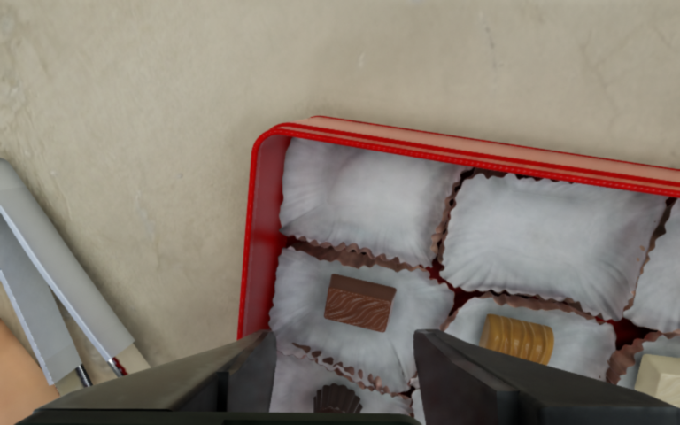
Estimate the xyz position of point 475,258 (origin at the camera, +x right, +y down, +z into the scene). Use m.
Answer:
(0.068, 0.023, 0.212)

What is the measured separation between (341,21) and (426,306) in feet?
0.484

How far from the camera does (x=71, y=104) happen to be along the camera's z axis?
0.774 ft

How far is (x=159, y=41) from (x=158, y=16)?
0.012 meters

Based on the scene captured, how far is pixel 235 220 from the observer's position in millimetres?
236

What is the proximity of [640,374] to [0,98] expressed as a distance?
37.3cm

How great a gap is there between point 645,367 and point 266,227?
194mm

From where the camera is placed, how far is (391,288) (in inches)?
8.77

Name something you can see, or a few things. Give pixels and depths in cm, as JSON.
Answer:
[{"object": "brown rectangular chocolate", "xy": [377, 310], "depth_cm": 21.4}]

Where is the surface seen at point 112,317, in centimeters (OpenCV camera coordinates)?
(-13.6, 6.3, 25.5)

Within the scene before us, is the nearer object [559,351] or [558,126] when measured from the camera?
[558,126]

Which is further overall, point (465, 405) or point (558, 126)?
point (558, 126)

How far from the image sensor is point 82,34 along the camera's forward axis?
224 millimetres

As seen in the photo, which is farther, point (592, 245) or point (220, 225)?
point (220, 225)

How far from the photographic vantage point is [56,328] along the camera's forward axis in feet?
0.859

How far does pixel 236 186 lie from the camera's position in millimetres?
230

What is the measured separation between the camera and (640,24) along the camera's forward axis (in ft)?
0.585

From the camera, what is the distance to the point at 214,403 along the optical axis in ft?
0.269
